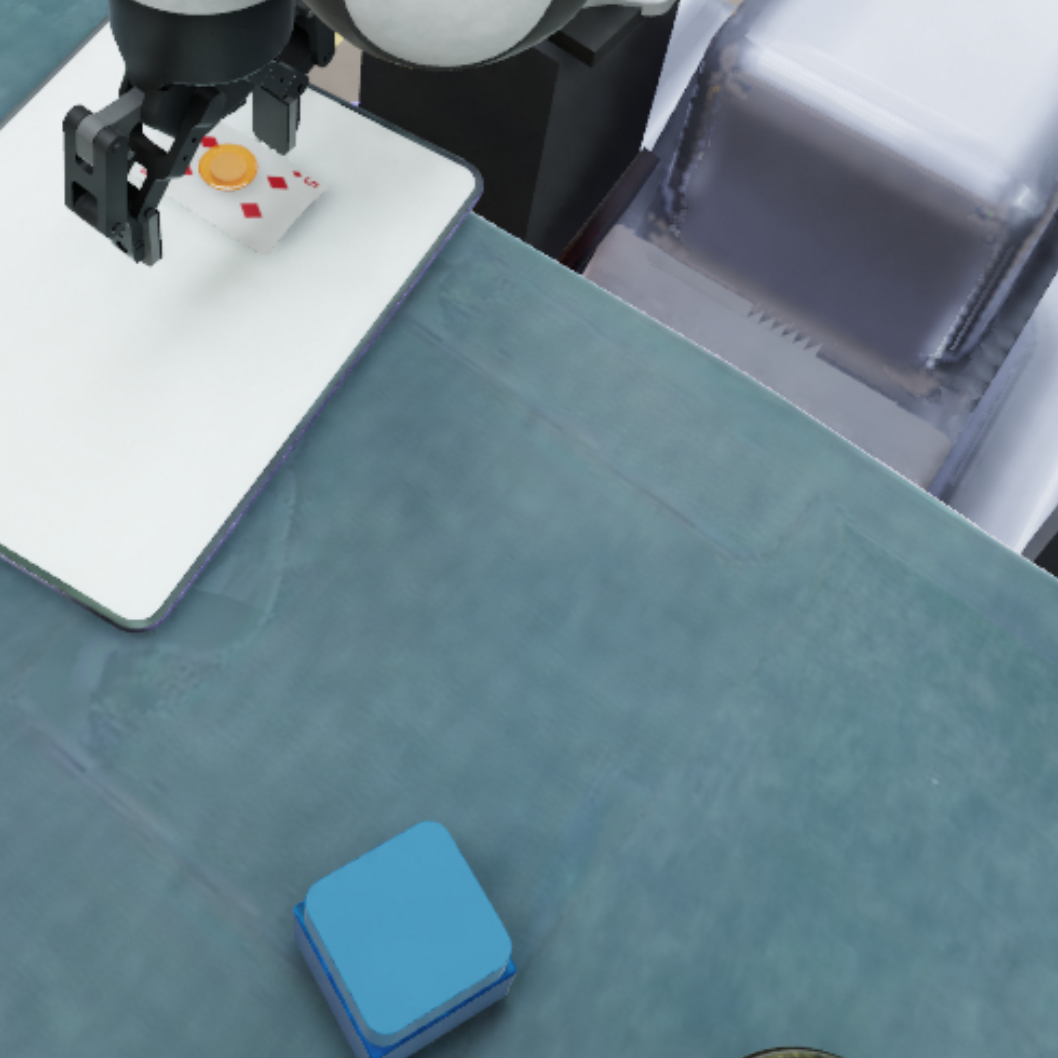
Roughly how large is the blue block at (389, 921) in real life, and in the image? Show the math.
Actual span ≈ 7.7 cm
Opposite edges: (354, 859), (451, 1029)
Apparent span = sqrt((451 - 354)^2 + (1029 - 859)^2) = 196 px
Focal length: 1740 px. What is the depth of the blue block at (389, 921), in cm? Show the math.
Distance = focal length * actual span / apparent span = 1740 * 7.7 / 196 = 68.4 cm
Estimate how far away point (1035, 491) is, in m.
1.252
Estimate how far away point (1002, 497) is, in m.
1.246
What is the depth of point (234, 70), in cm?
68.7
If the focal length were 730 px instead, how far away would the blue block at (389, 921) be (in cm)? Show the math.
Distance = focal length * actual span / apparent span = 730 * 7.7 / 196 = 28.7 cm
